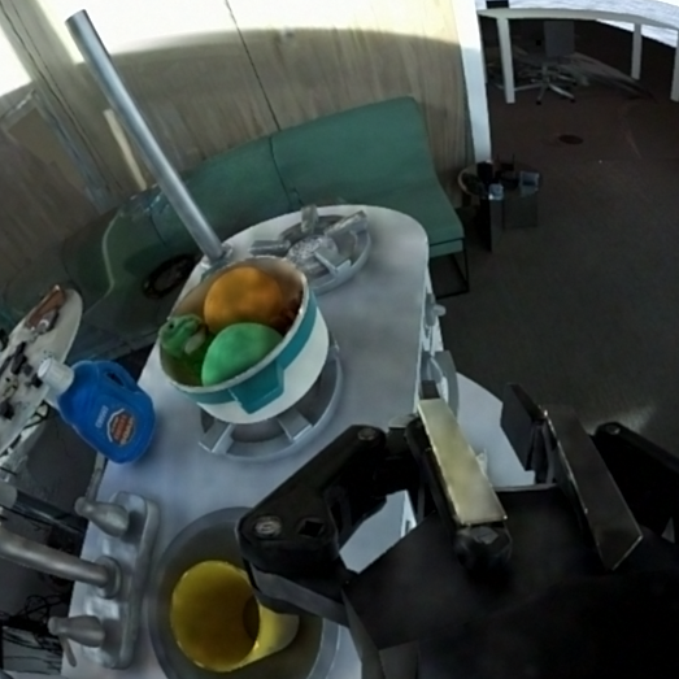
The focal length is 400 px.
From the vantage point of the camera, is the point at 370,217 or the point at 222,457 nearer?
the point at 222,457

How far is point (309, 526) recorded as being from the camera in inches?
3.23

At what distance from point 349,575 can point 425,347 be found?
1.074 ft

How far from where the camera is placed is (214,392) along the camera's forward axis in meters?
0.243

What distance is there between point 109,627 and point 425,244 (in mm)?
455

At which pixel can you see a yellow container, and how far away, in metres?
(222,600), 0.260 metres

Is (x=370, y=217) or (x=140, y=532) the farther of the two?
(x=370, y=217)

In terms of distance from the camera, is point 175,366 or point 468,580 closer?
point 468,580

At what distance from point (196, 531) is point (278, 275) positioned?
212 mm

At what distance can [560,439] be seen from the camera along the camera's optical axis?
3.61 inches

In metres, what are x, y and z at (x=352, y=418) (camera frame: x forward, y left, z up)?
(0.295, -0.009, -0.059)

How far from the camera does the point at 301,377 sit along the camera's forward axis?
0.271 m

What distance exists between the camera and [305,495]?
9.1cm

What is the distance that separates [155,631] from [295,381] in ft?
0.749

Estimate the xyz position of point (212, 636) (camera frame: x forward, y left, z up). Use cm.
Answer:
(23.0, 10.3, -21.6)

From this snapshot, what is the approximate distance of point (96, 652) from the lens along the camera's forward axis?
0.212 meters

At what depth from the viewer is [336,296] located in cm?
38.3

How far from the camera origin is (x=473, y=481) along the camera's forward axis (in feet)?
0.258

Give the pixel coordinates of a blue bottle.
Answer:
(125,412)

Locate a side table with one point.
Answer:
[510, 197]
